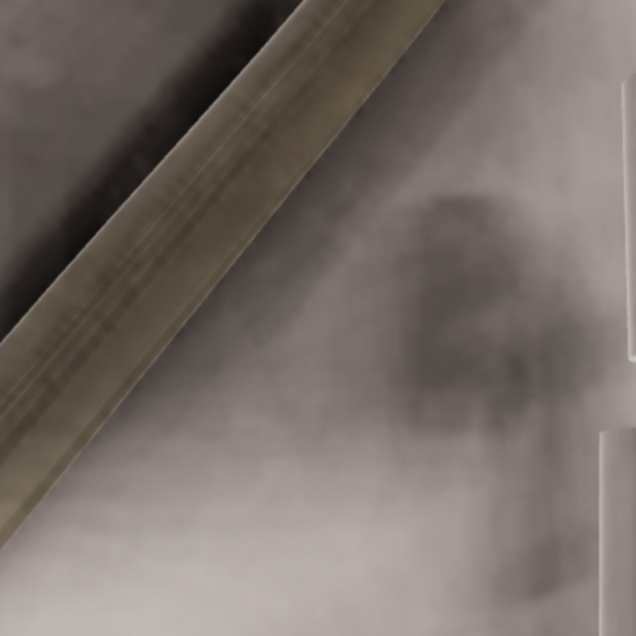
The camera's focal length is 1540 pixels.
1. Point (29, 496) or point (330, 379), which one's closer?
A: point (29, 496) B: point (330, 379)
A: point (29, 496)
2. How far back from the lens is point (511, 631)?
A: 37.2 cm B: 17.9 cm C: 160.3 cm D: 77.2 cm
B: 17.9 cm
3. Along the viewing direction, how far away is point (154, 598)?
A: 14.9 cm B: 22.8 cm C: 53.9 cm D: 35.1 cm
A: 14.9 cm
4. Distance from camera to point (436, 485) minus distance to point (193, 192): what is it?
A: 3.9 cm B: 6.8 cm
A: 3.9 cm
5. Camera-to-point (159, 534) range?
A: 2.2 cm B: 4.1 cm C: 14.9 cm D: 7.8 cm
C: 14.9 cm
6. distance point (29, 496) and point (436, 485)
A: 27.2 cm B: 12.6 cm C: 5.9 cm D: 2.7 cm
C: 5.9 cm
